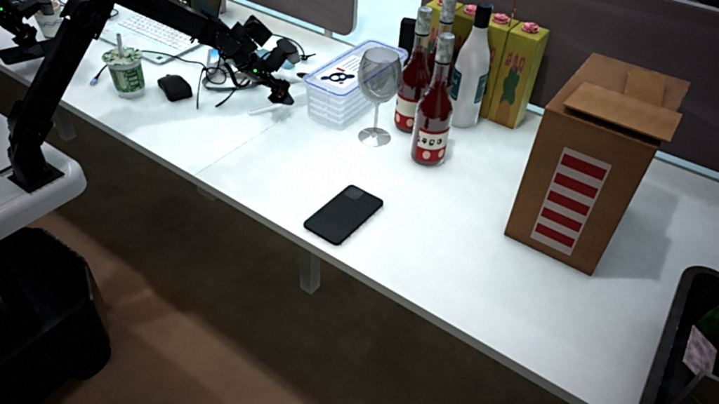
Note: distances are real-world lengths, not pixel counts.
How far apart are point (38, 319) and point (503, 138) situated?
1.263 meters

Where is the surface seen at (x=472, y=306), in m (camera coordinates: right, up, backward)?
(0.193, -0.180, -0.915)

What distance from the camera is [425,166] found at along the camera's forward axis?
3.942 feet

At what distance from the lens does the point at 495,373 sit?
165.2 centimetres

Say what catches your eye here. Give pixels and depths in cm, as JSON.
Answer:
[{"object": "syrup bottle", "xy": [438, 124], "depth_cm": 112.1}, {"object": "juice carton", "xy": [523, 69], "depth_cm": 122.8}, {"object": "black rectangular slab", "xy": [330, 216], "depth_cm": 105.0}, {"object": "wine glass", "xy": [378, 88], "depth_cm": 113.3}, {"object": "white bottle", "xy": [472, 77], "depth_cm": 122.6}]

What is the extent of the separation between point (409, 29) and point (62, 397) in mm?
1415

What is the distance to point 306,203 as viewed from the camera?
1089 mm

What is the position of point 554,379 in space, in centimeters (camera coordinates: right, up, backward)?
(29.9, -27.3, -82.0)

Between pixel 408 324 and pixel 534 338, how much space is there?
924 millimetres

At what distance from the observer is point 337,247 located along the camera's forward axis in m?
1.002

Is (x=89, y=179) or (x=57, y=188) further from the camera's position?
(x=89, y=179)

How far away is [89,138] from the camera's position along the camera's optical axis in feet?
8.005

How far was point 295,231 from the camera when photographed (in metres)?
1.027

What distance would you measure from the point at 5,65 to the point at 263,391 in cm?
115.0

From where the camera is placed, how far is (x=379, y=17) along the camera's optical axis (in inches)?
70.99

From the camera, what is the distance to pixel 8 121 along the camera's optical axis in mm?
1036

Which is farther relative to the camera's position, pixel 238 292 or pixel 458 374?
pixel 238 292

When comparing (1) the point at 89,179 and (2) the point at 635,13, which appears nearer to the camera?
(2) the point at 635,13
